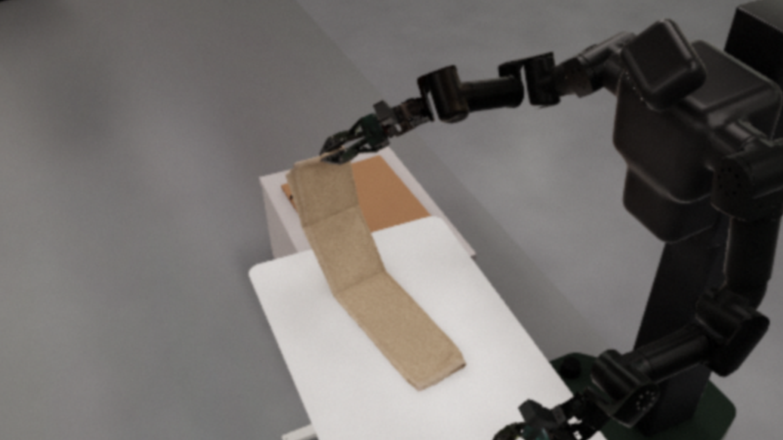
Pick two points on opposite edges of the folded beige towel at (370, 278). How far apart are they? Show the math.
True size ≈ 65.4 cm
Edges: (303, 160), (432, 385)
Size in pixels = √((432 − 303)² + (385 − 160)²) = 259 px
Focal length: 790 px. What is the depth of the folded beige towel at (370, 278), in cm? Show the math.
Distance = focal length × true size / size in pixels = 790 × 65.4 / 259 = 199.5 cm
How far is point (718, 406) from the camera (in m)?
2.394
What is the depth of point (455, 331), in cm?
202.9
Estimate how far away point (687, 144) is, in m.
1.467
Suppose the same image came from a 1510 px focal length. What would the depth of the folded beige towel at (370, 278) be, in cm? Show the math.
Distance = focal length × true size / size in pixels = 1510 × 65.4 / 259 = 381.3 cm
